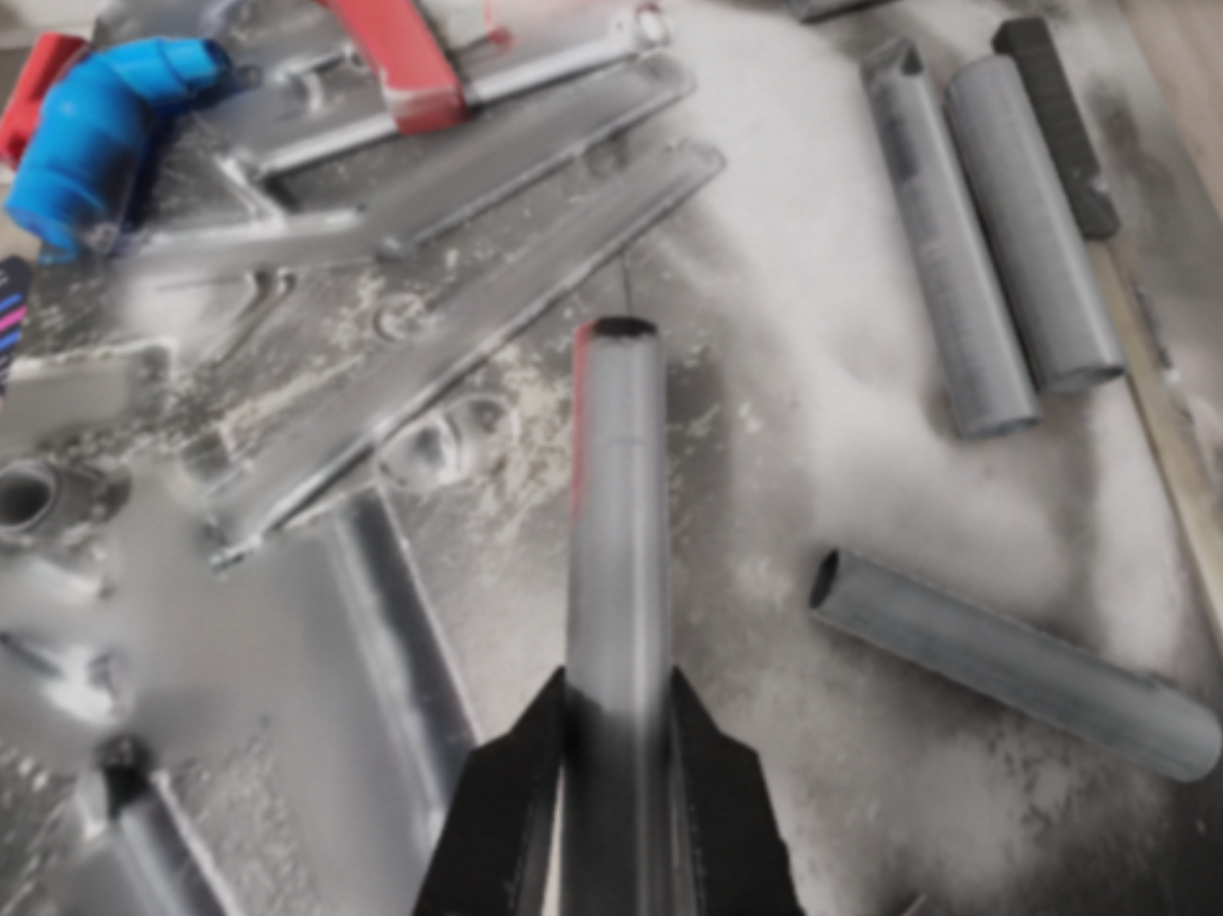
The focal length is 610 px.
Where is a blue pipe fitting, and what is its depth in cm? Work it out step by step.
Location: (52, 140)
Edges: (15, 224), (148, 39)
Size in pixels = √((148 − 15)² + (224 − 39)²) = 228 px
Actual size ≈ 8.3 cm
Distance = focal length × actual size / size in pixels = 610 × 8.3 / 228 = 22.2 cm
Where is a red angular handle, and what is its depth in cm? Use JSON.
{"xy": [416, 73], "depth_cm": 22.7}
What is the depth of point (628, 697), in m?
0.113
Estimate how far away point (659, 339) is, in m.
0.142
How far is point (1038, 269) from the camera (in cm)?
20.0
